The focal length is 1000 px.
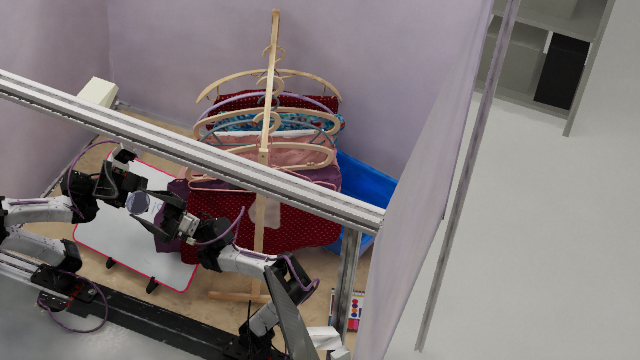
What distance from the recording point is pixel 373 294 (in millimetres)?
2252

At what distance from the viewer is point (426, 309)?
3.58 metres

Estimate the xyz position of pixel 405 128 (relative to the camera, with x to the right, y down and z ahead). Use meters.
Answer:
(0.264, -0.159, 3.091)

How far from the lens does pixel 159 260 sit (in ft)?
9.49

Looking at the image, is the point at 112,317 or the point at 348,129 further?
the point at 348,129

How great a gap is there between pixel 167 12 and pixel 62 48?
13.57 inches

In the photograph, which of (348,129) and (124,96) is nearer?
(348,129)

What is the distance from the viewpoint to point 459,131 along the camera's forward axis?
2.95 metres

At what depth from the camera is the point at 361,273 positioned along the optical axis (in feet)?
9.90

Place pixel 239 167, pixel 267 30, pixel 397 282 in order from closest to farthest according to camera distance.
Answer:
pixel 239 167, pixel 397 282, pixel 267 30

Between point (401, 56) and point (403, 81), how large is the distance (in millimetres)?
89

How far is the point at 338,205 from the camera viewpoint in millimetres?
1837

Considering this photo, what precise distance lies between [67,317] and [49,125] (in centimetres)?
64.8

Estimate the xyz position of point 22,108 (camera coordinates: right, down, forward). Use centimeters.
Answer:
(-87.2, -21.0, 293.1)

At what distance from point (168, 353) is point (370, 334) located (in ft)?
2.10

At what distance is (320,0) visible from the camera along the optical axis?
2.89 m

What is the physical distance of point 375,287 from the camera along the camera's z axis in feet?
7.37

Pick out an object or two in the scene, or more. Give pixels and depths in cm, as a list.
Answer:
- beige hanger [302,146]: 274.7 cm
- wooden clothes rack [264,153]: 248.1 cm
- pale cream hanger [216,85]: 290.2 cm
